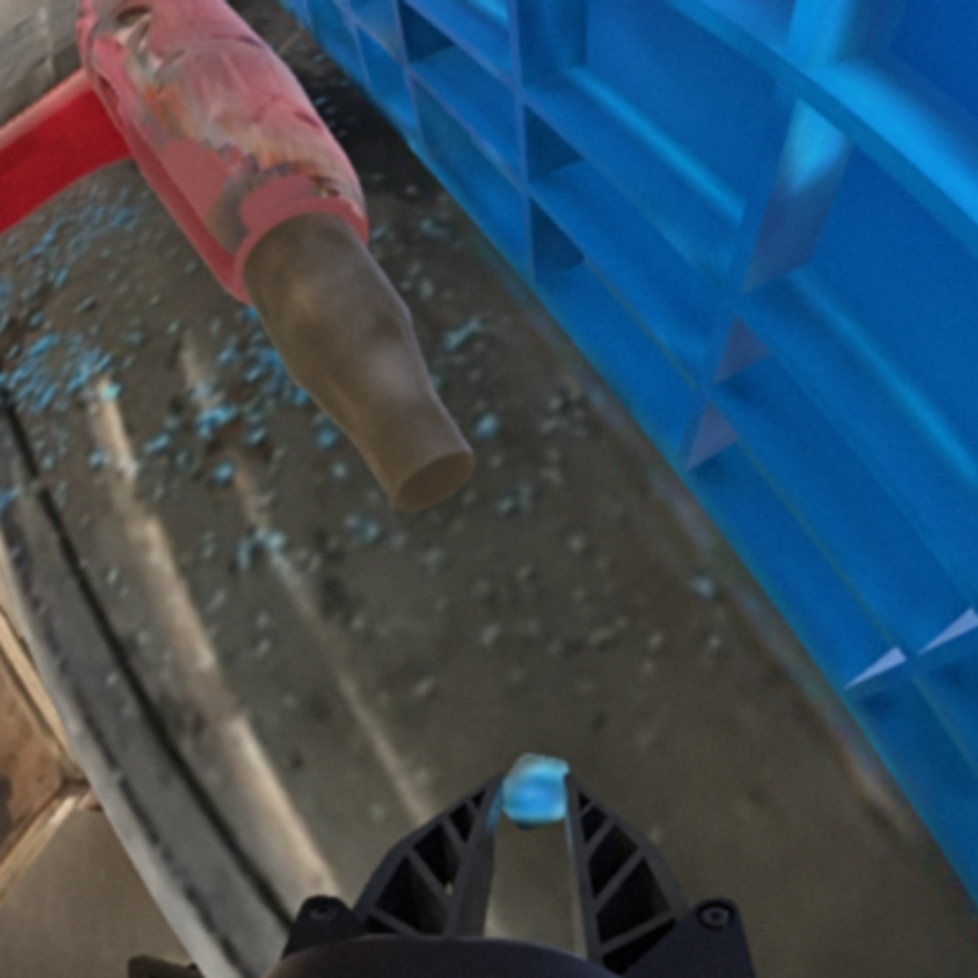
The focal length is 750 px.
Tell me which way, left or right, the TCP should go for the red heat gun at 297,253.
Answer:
Left.
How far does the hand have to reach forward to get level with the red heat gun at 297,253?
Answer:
About 0.049 meters.
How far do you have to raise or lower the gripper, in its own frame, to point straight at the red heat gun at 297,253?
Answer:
0.118 meters up.
